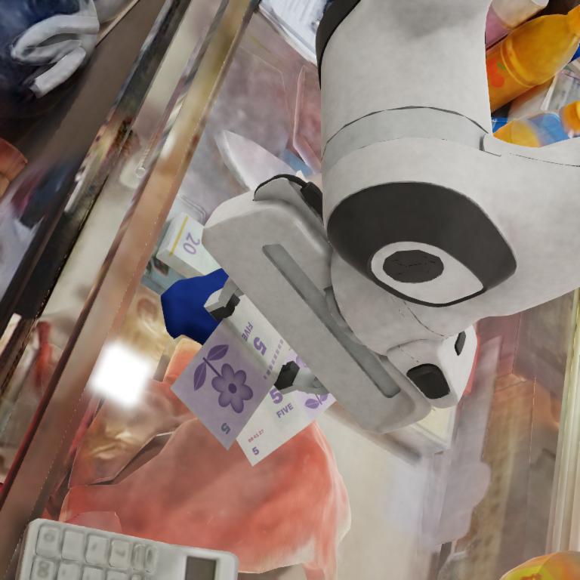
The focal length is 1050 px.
the spot at pixel <371, 125> camera depth (centimeters): 54.5
depth to the orange drink bottle at <539, 41> (centimeters): 110.0
distance the spot at pixel <507, 273> to the orange drink bottle at <539, 41> (centimeters): 60.2
depth at the spot at pixel <35, 49> (centimeters): 151.2
extra camera distance the spot at pixel <178, 114> compared to the spot at pixel <507, 273> (centimeters): 39.5
measured depth of the spot at pixel <70, 69> (centimeters): 153.9
lens-to-spot at pixel <40, 42> distance (centimeters): 153.4
